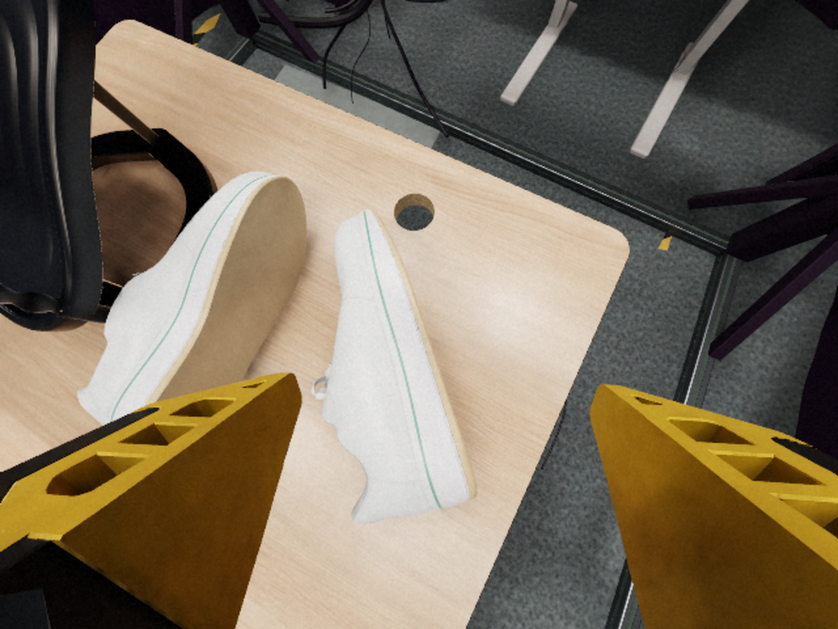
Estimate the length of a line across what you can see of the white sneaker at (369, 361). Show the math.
Real span ≈ 23.0 cm
Endpoints: (333, 248), (418, 514)
Span in pixels = √((418 − 333)² + (514 − 248)²) = 279 px
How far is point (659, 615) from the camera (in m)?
0.062
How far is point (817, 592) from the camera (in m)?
0.036
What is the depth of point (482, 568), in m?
0.276
